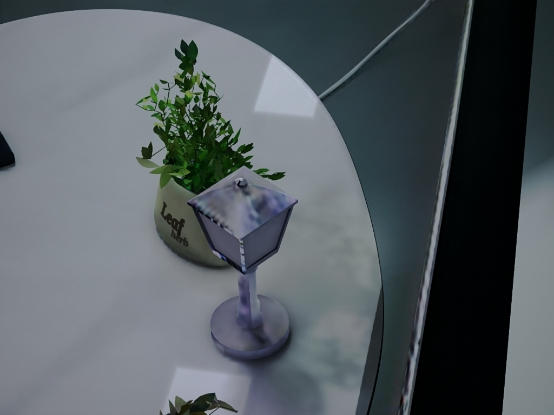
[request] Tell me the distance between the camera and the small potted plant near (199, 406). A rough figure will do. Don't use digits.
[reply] One hundred eighteen centimetres.
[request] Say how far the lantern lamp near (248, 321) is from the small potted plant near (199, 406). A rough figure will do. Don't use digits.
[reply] Sixteen centimetres.
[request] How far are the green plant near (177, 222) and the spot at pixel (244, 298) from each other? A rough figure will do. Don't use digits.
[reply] Fifteen centimetres.
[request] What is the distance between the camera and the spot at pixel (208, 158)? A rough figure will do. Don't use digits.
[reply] One hundred thirty-three centimetres.
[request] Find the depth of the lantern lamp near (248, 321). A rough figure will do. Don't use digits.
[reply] One hundred thirty-two centimetres.
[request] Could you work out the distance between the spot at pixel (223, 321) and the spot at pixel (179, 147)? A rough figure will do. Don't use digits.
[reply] Eighteen centimetres.
